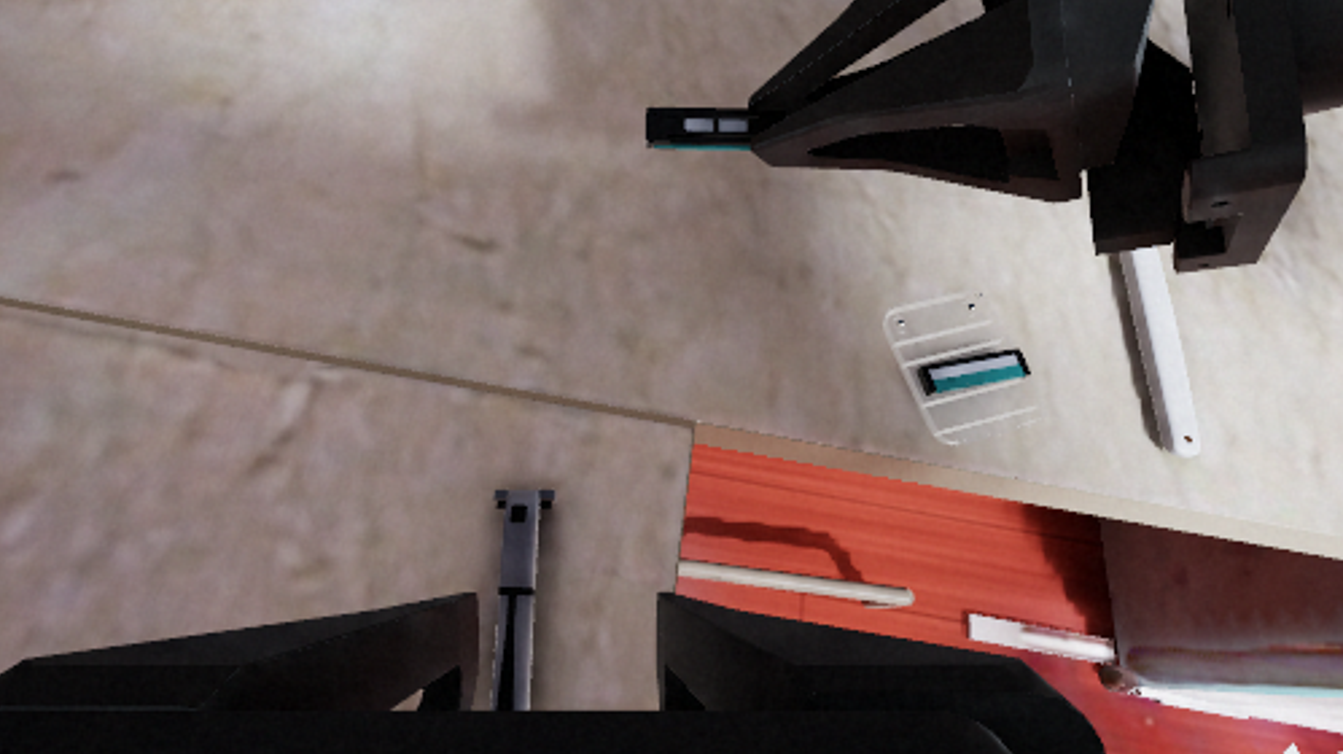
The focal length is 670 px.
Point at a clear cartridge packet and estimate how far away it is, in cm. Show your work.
Location: (972, 348)
Endpoints: (930, 296), (995, 435)
Span in pixels = sqrt((995 - 930)^2 + (435 - 296)^2) = 153 px
Physical span ≈ 5.7 cm
Depth = focal length * physical span / span in pixels = 670 * 5.7 / 153 = 25.0 cm
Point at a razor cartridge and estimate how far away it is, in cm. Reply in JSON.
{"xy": [719, 122], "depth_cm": 19.1}
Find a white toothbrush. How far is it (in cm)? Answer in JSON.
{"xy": [1180, 399], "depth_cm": 24.4}
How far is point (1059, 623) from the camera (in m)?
0.812
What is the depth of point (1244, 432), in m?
0.249
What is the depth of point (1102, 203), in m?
0.151
